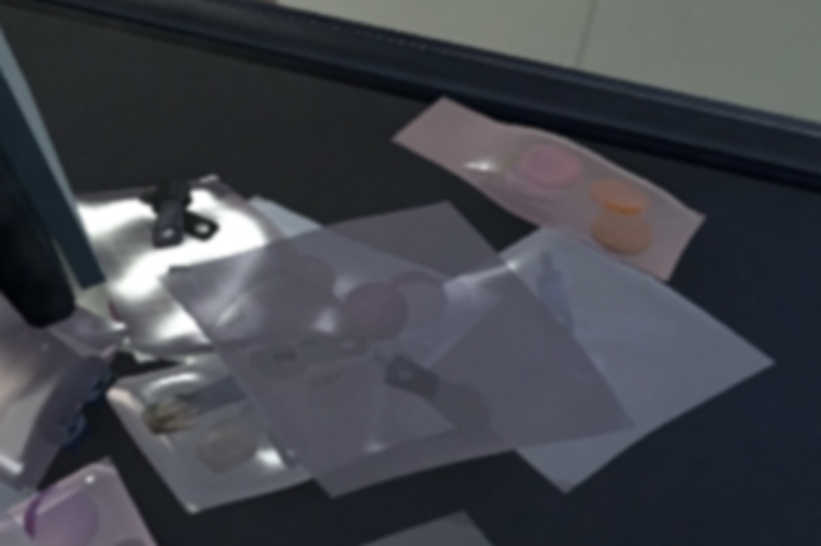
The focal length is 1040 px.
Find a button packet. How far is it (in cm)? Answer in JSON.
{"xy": [566, 170], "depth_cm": 25.3}
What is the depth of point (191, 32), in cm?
28.4
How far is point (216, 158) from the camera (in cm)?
26.7
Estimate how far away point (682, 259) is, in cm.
25.7
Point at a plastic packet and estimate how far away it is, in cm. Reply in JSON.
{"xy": [298, 315], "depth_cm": 22.5}
